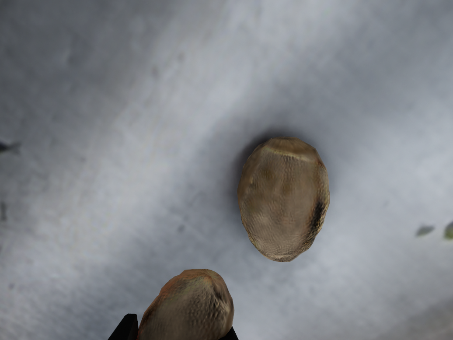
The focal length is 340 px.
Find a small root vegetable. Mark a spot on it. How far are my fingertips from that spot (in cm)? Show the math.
Where the fingertips would meet: at (175, 324), depth ≈ 10.6 cm
Small root vegetable: at (295, 187), depth ≈ 12.7 cm
Ahead = object depth - fingertip depth = 12.7 - 10.6 = 2.1 cm
Right of the fingertips ≈ 4.3 cm
Down from the fingertips ≈ -4.2 cm
Total distance = sqrt(ahead^2 + right^2 + down^2) = sqrt(2.1^2 + 4.3^2 + (-4.2)^2) = 6.4 cm
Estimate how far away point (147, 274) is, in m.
0.191
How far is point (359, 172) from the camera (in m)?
0.159
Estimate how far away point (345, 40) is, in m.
0.139
